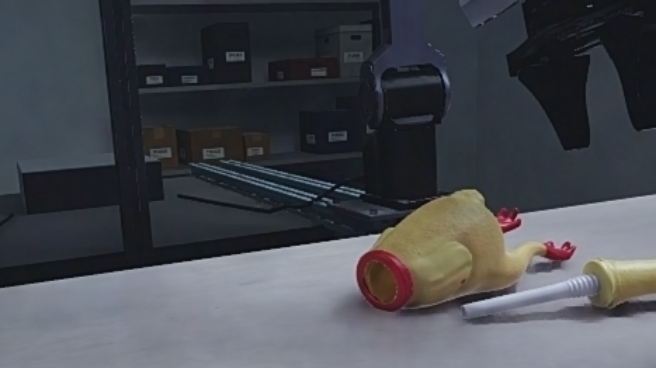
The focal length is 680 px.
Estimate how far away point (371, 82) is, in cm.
78.7
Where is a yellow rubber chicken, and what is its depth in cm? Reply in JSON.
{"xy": [441, 250], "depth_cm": 50.9}
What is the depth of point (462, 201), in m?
0.543
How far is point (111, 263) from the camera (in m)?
0.839
